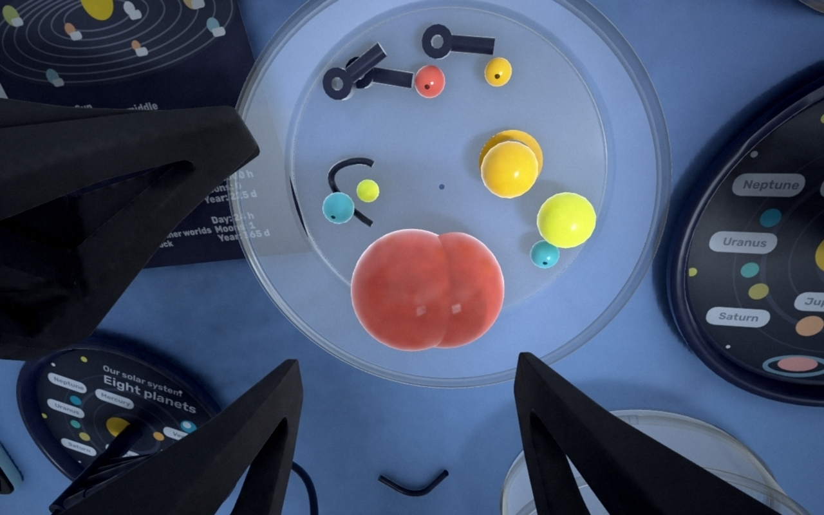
lateral gap from the jaws to the red planet ball seen at (462, 297) (metres; positive means right): 0.017
the red planet ball seen at (462, 297) axial distance ahead of gripper (metres): 0.021
L/R of the orange planet ball seen at (512, 175) w.r.t. gripper: right
